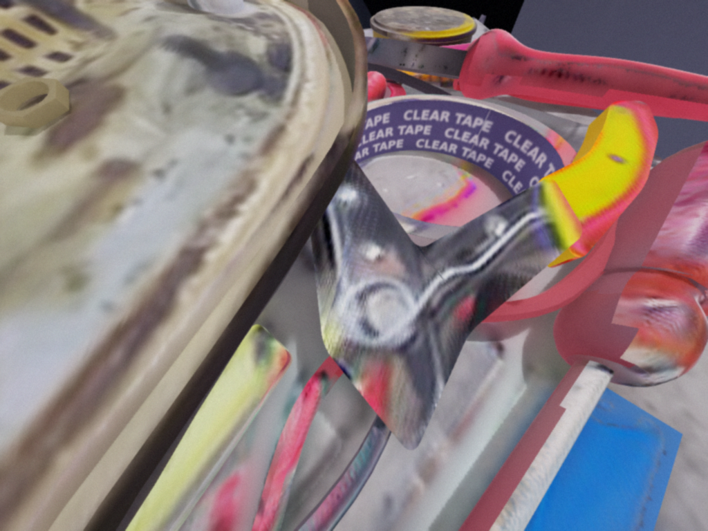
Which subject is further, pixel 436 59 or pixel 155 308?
pixel 436 59

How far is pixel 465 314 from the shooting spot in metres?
0.054

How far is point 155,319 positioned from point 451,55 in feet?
0.586

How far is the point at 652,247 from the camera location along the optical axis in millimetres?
64

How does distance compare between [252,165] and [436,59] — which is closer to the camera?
[252,165]

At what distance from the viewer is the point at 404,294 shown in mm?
53

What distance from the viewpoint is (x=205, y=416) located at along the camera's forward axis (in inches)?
2.49

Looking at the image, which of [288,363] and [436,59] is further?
[436,59]

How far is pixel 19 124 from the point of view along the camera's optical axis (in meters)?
0.042

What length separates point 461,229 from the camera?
0.188 ft

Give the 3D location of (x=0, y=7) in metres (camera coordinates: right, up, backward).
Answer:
(-0.096, 0.070, -0.061)

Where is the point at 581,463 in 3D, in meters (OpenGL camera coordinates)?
(0.058, -0.051, -0.058)

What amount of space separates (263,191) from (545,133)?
0.389ft

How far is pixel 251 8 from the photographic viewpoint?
69 mm

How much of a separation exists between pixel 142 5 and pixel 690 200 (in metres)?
0.168

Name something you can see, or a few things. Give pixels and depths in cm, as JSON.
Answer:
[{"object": "small brass nut", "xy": [36, 117], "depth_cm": 4.2}, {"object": "red handled pliers", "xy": [501, 53], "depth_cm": 11.3}]

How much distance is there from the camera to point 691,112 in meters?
0.110

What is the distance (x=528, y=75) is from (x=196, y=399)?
18.2cm
